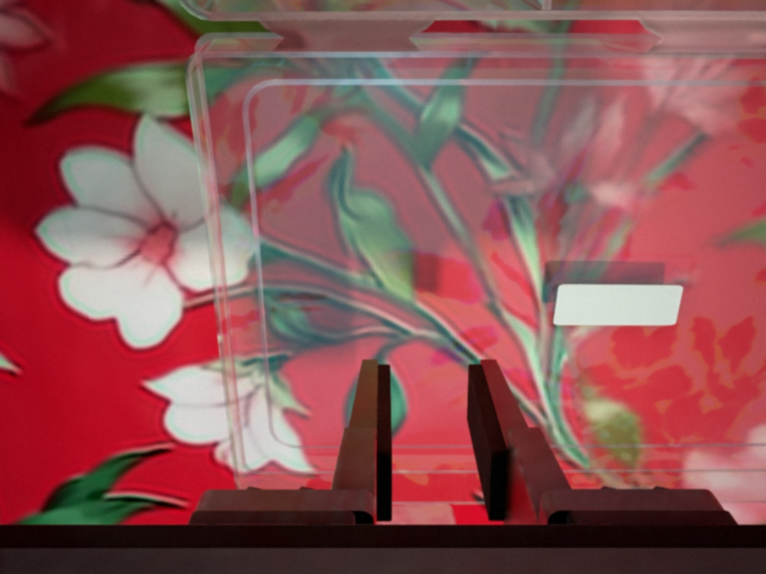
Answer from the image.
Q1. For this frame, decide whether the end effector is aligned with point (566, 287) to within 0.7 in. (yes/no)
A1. no

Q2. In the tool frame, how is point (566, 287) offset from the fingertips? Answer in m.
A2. The gripper should go 0.041 m right, 0.014 m up and 0.041 m forward.

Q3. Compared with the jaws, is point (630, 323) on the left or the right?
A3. Going by the photo, right.

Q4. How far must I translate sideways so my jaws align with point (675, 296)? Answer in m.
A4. Around 0.073 m right.

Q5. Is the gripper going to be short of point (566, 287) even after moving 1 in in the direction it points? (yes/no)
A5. yes

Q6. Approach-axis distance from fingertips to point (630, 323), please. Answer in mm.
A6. About 44 mm.

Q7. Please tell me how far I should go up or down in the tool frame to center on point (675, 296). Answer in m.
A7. For the arm to point straight at point (675, 296), its up/down shift in the tool frame is 0.011 m up.

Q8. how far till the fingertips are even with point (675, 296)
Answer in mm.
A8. 42 mm forward.

